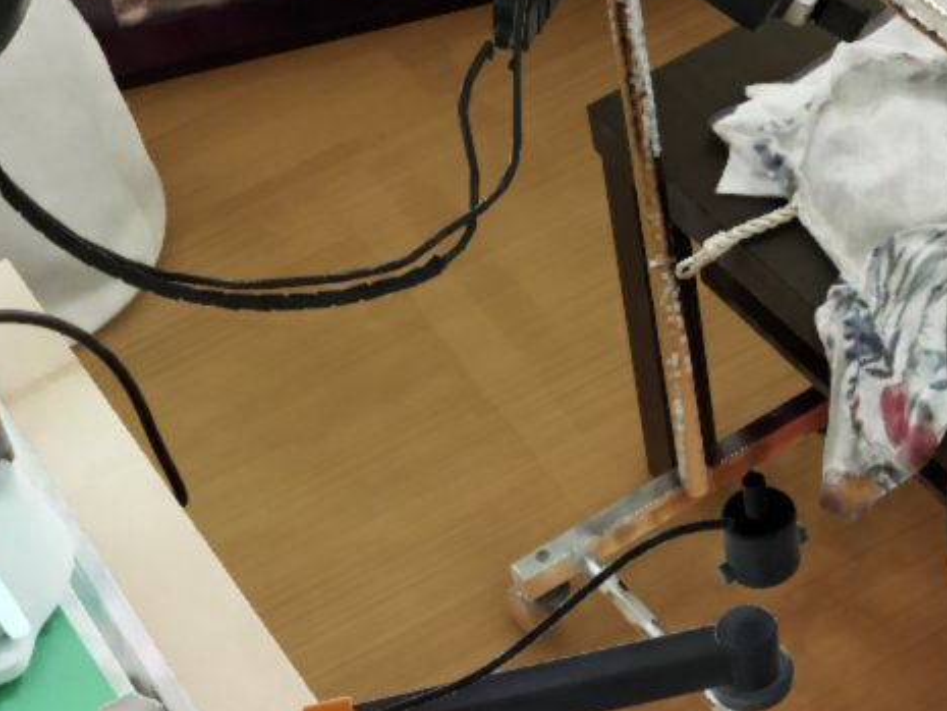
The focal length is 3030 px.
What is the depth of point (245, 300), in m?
1.53
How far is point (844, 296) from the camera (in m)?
2.29
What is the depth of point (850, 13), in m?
1.53
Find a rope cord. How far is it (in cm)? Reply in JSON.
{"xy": [756, 227], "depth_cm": 237.1}
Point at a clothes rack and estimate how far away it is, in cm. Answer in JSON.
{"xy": [628, 522], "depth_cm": 265.0}
